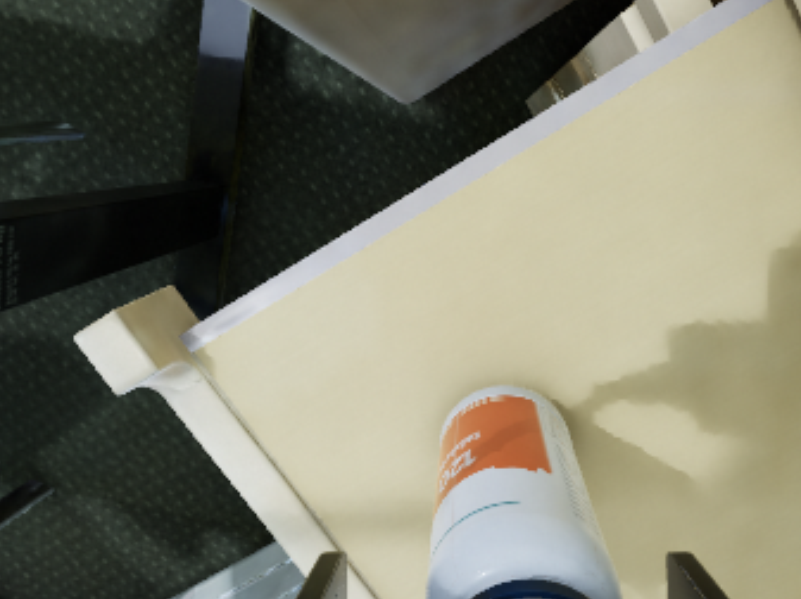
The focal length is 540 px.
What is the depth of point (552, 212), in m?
0.198
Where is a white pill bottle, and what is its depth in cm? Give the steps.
Location: (524, 509)
Edges: (430, 550), (608, 550)
Size in the image = 608 - 430 = 178 px
Physical size ~ 4.7 cm
Depth = focal length * physical size / size in the image = 540 * 4.7 / 178 = 14.3 cm
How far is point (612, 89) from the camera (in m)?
0.189
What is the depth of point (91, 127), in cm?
85.6
